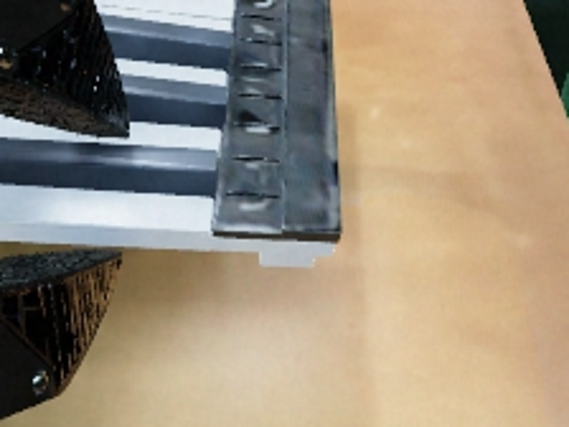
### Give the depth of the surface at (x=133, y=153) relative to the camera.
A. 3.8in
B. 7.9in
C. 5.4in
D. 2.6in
B.

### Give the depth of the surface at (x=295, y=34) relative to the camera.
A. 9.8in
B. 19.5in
A.

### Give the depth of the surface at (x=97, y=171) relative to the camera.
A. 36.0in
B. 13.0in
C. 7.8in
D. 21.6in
C.

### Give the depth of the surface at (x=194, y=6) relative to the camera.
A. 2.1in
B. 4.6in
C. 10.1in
C.

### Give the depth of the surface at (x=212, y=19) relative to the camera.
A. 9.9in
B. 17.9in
A.

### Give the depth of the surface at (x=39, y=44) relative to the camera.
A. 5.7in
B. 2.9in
A.

